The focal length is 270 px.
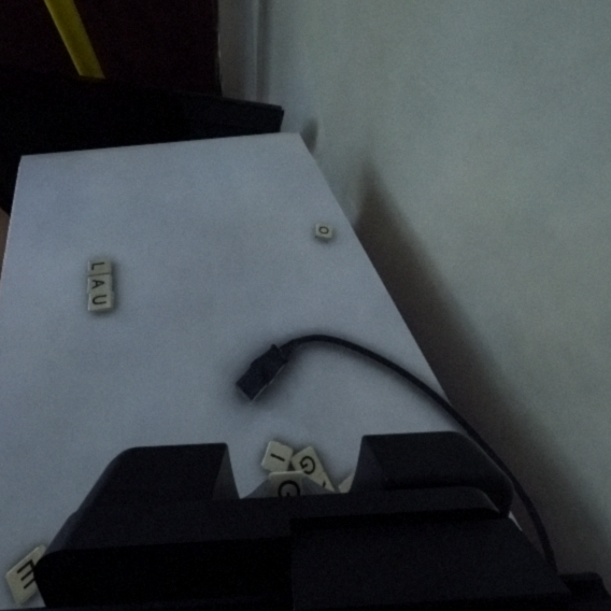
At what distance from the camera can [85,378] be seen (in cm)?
19.8

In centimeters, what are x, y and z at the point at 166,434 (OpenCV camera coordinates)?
(-10.7, 9.6, 19.3)

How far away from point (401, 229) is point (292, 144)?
0.196m

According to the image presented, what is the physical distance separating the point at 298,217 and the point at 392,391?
211mm

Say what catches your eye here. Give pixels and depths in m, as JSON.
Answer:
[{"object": "black power cable", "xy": [255, 377], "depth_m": 0.204}]

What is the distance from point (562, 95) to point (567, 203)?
0.074 metres

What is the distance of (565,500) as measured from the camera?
25.8cm

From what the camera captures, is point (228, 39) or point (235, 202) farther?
point (228, 39)

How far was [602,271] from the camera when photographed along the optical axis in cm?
20.5

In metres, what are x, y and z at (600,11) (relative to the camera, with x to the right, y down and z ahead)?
(0.177, -0.180, 0.181)

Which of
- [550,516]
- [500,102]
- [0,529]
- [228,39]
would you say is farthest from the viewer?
[228,39]

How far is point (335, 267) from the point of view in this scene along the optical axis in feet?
0.964

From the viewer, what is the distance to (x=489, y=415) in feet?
1.018

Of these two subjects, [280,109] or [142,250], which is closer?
[142,250]

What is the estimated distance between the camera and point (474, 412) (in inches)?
12.90

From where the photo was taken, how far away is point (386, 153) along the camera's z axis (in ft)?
1.243

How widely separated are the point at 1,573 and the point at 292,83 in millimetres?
856

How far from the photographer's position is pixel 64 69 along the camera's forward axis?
33.68 inches
